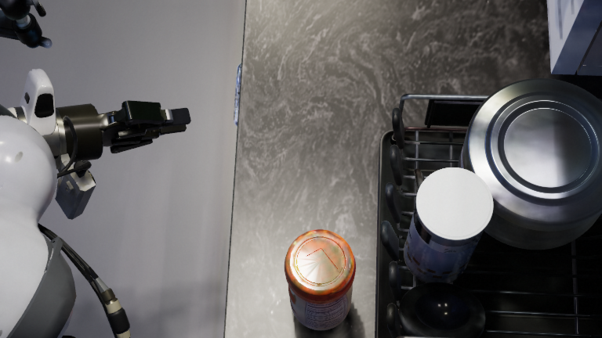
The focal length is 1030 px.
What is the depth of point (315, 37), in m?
1.365
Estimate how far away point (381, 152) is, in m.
1.254
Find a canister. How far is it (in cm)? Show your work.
Pixel: (459, 216)
Edges: (412, 218), (481, 234)
Span in the image = √((481 - 412)² + (234 - 218)²) = 71 px
Actual span ≈ 7.3 cm
Depth = focal length × actual span / span in the image = 1030 × 7.3 / 71 = 105.9 cm
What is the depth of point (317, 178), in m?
1.291
